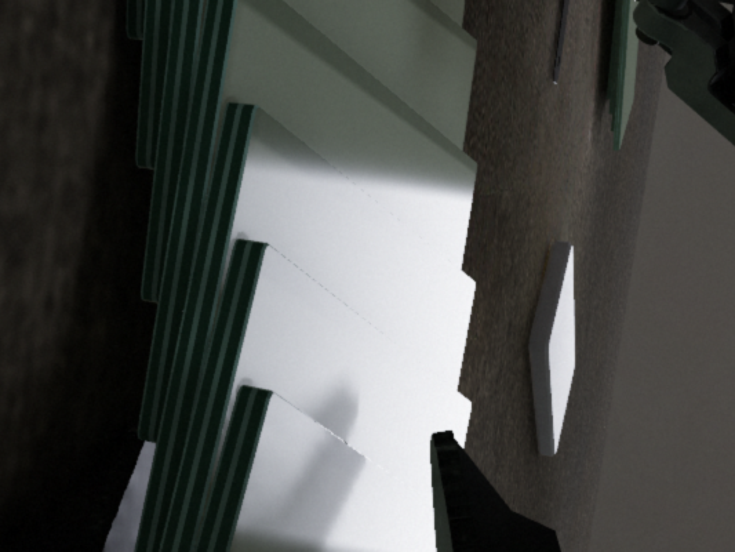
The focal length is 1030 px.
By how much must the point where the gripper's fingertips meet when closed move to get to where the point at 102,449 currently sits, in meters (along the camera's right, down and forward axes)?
(-0.028, -0.002, -0.015)

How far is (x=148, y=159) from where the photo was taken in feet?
0.47

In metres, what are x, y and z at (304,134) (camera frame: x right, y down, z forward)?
(-0.010, -0.022, 0.164)

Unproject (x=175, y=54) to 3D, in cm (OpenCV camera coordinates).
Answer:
(-2.6, -2.9, 13.7)

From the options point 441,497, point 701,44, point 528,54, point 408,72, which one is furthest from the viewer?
point 528,54

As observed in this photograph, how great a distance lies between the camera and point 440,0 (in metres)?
0.26

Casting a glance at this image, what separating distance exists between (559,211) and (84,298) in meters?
0.49

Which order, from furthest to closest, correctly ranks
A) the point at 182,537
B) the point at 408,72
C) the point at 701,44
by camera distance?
the point at 408,72 → the point at 701,44 → the point at 182,537

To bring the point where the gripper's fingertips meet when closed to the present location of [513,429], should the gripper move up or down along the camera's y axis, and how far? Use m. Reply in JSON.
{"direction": "down", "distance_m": 0.055}

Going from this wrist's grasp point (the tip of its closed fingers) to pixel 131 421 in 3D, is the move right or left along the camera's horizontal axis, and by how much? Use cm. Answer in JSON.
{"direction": "left", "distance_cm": 2.5}

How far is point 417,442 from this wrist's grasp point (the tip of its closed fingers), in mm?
61

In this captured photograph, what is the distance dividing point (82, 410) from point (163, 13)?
2.27 inches

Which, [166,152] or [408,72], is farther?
[408,72]

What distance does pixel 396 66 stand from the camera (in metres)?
0.22

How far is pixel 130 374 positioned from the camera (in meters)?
0.16

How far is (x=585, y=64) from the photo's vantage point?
2.044 ft

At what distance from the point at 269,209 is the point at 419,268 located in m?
0.09

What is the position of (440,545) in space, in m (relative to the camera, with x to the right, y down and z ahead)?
(0.010, 0.038, 0.148)

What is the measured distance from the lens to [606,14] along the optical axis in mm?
685

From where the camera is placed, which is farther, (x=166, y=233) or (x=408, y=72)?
(x=408, y=72)

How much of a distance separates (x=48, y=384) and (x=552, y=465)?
679 millimetres

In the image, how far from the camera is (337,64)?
17.3cm

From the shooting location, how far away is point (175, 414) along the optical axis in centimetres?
13.1

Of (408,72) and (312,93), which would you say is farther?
(408,72)

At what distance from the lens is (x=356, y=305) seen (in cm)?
18.7

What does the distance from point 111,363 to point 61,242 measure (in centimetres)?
2.5
